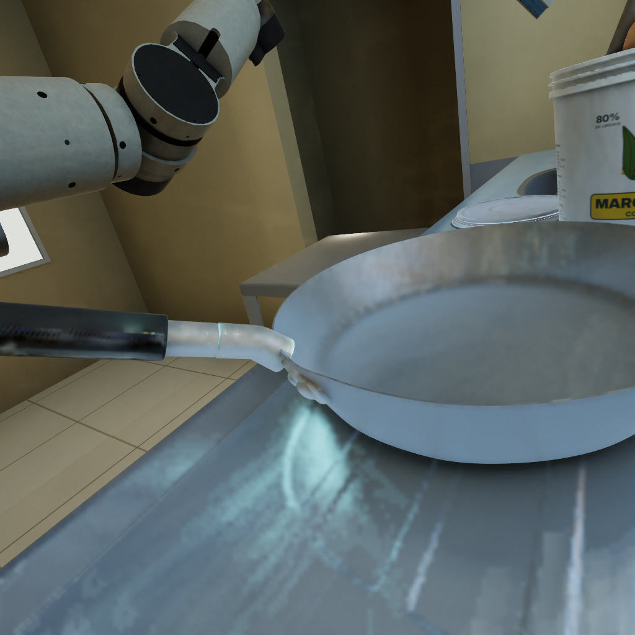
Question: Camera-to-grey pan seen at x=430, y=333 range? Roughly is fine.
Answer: 35 centimetres

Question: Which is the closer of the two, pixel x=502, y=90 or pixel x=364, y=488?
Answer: pixel x=364, y=488

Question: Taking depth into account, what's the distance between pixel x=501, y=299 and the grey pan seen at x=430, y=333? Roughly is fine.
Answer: 9 centimetres

